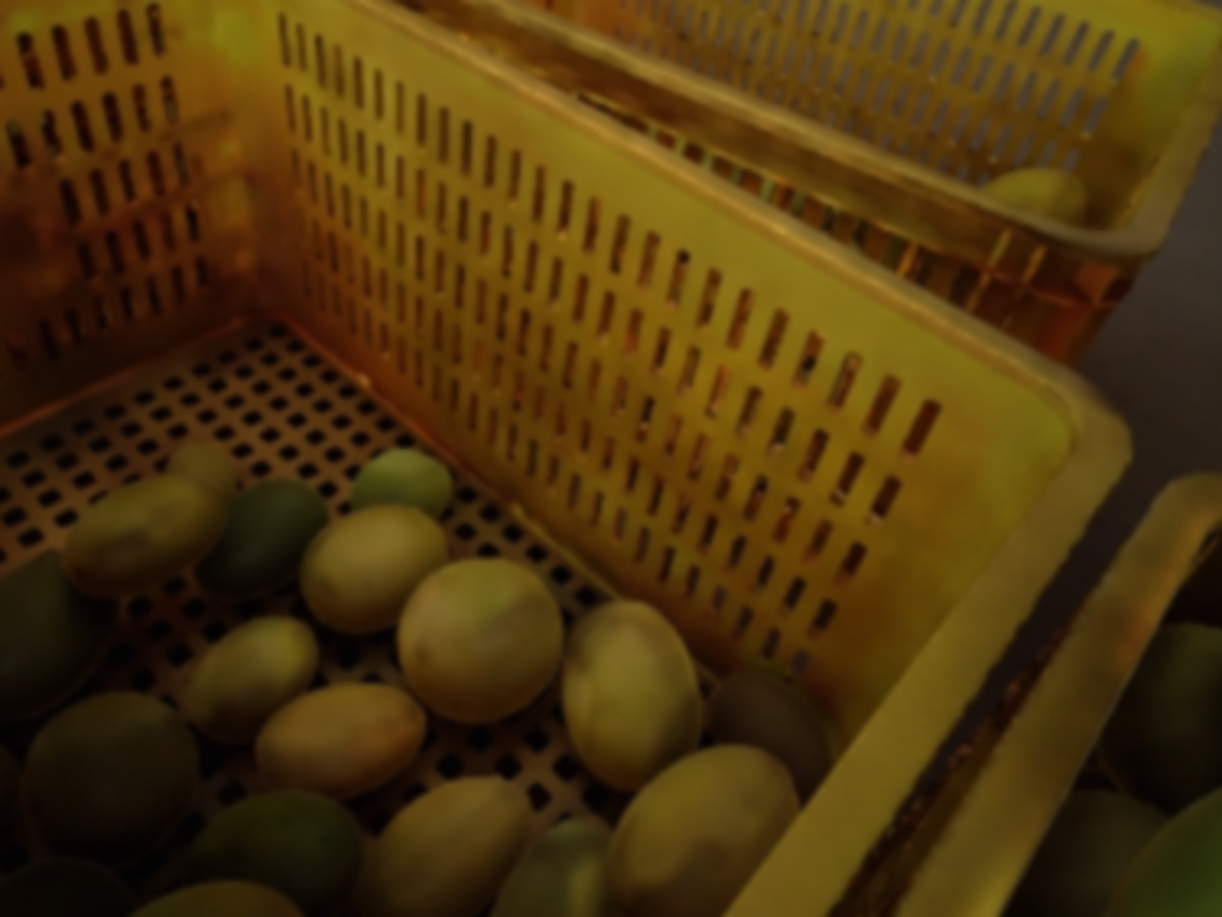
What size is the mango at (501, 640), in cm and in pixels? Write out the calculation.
Physical size ≈ 7.2 cm
Opposite edges: (399, 640), (561, 640)
Size in the image = 561 - 399 = 162 px
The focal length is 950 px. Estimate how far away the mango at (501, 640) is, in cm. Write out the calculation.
Distance = focal length × physical size / size in the image = 950 × 7.2 / 162 = 42.2 cm
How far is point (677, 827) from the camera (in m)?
0.35
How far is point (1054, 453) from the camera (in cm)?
29.2
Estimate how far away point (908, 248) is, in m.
0.40
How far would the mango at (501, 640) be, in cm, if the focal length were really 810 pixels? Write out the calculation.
Distance = focal length × physical size / size in the image = 810 × 7.2 / 162 = 36.0 cm
